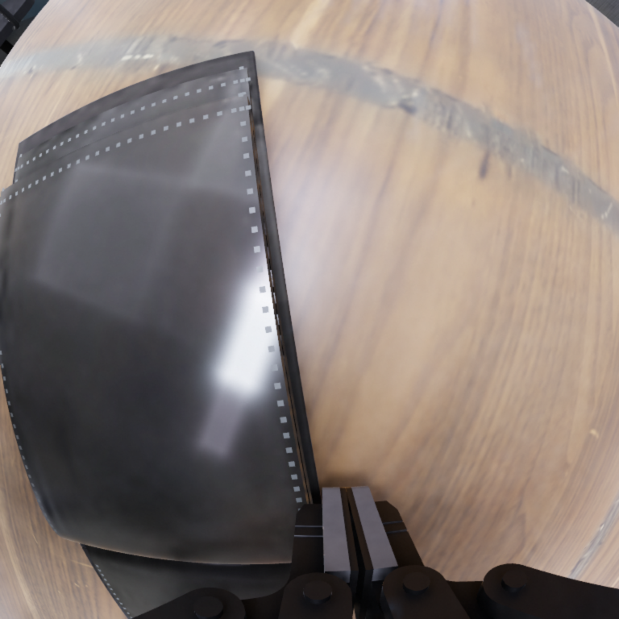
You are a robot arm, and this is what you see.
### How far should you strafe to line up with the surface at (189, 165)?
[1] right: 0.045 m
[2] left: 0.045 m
2

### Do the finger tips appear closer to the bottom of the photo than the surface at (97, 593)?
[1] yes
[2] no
2

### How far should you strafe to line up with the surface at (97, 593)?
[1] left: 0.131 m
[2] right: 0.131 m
1

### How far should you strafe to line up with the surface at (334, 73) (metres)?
Left: 0.001 m.

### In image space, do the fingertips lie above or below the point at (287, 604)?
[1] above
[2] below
1

